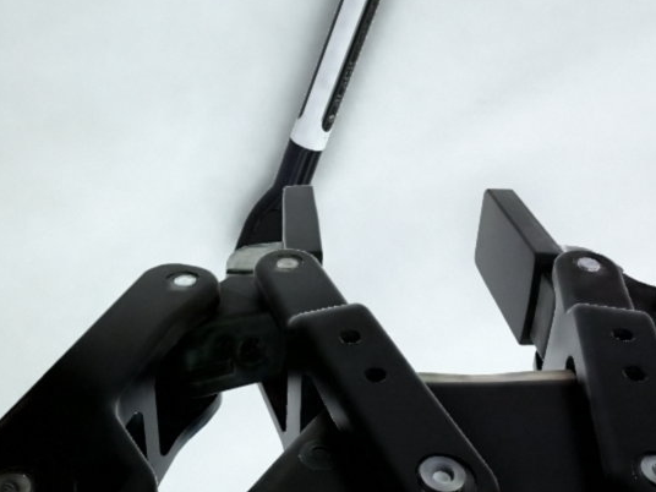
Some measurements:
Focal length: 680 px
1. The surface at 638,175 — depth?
approximately 0.217 m
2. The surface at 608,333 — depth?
approximately 0.101 m
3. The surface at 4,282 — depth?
approximately 0.223 m
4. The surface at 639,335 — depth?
approximately 0.101 m
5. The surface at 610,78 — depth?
approximately 0.202 m
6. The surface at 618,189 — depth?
approximately 0.219 m
